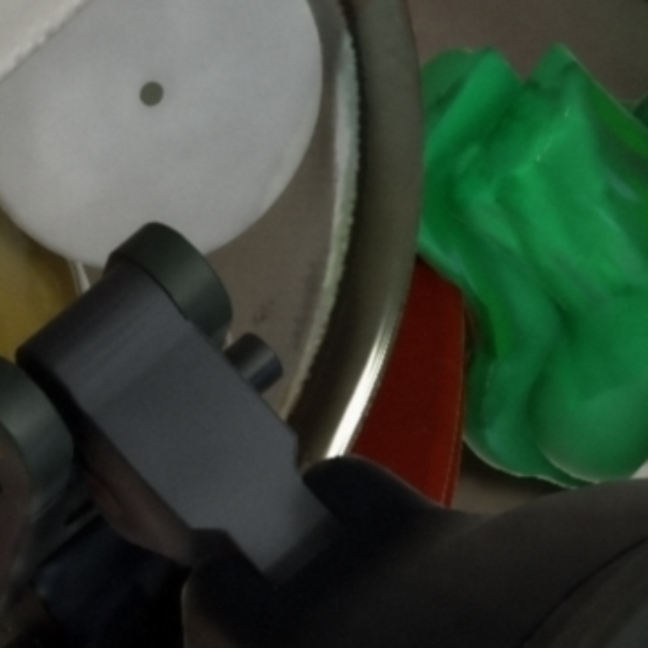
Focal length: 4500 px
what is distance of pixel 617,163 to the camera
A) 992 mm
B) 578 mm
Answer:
B
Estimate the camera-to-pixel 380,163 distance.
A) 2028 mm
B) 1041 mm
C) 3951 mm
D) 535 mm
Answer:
D
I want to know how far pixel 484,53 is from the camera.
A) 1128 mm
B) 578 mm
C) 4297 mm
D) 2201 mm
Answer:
B
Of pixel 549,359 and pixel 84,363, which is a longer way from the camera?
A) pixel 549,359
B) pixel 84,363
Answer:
A
